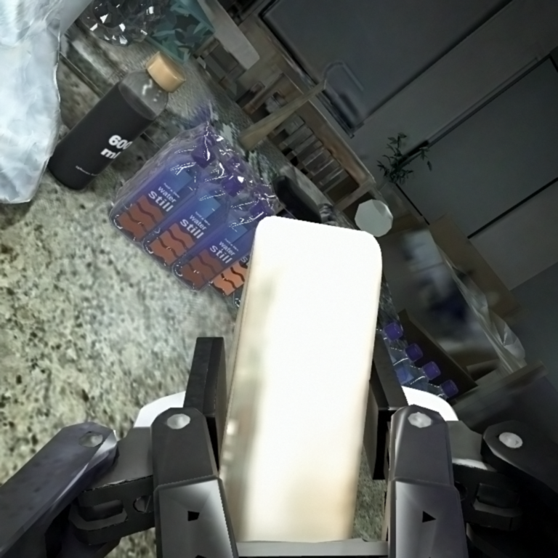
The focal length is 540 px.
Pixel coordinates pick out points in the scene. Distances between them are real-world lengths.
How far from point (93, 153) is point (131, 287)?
0.192 metres

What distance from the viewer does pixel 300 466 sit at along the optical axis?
129 millimetres

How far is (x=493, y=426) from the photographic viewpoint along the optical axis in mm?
116

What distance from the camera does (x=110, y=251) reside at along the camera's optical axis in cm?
78.0

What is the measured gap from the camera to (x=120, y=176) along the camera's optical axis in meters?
0.929

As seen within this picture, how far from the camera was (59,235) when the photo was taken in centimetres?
71.1

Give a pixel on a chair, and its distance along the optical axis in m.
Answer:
(337,142), 1.770 m

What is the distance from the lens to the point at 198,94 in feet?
3.718

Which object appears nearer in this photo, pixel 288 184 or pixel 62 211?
pixel 62 211

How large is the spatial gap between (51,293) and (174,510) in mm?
604

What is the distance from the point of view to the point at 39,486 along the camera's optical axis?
3.93 inches

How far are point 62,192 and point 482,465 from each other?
0.764 metres

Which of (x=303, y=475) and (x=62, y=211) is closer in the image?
(x=303, y=475)

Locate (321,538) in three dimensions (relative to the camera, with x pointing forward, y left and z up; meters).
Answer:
(0.126, -0.010, -0.060)

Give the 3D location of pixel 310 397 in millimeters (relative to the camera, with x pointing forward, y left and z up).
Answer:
(132, -8, -29)

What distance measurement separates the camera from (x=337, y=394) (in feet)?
0.434

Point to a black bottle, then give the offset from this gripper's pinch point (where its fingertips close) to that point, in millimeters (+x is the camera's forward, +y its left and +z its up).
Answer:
(128, 114), offset (558, 204, 243)

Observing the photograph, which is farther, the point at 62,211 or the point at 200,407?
the point at 62,211

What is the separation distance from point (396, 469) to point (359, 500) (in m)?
0.907
